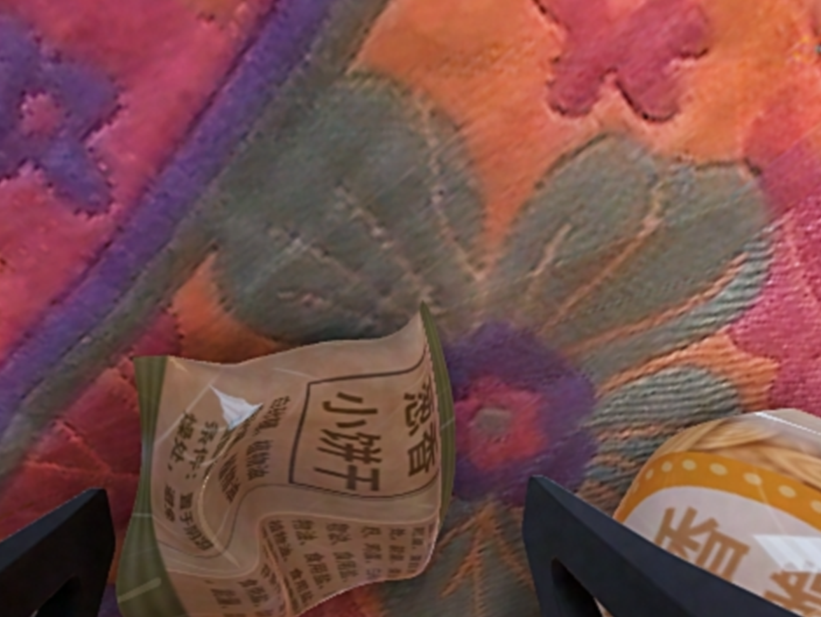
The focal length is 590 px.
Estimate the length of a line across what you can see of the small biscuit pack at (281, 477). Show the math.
Actual span ~ 6.1 cm
Edges: (133, 507), (454, 443)
Span in pixels = sqrt((454 - 133)**2 + (507 - 443)**2) = 327 px
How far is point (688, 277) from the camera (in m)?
0.113
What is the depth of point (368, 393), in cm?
10.0
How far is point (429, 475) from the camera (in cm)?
10.9
